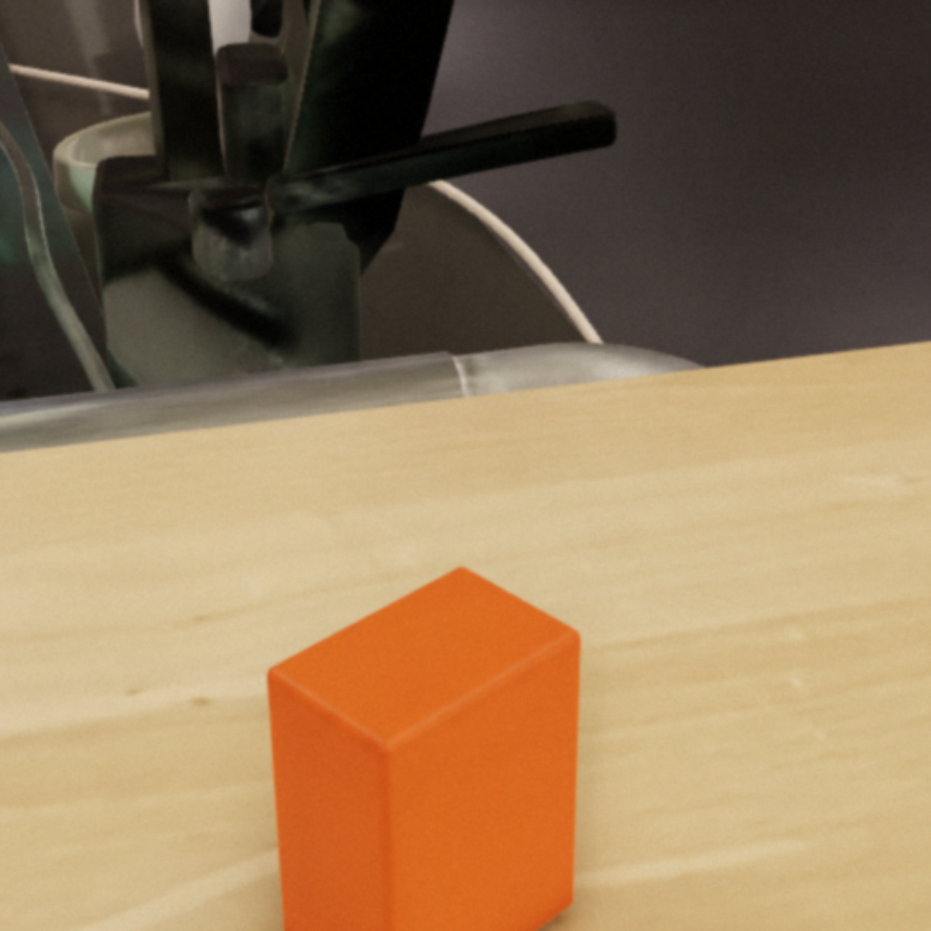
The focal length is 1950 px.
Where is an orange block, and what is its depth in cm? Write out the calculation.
Pixel: (474, 696)
Edges: (273, 777), (577, 777)
Apparent size = 577 - 273 = 304 px
Physical size ≈ 3.2 cm
Distance from the camera = focal length · physical size / apparent size = 1950 · 3.2 / 304 = 20.5 cm
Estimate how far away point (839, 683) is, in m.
0.255
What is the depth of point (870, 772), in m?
0.239
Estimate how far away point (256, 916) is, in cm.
21.4
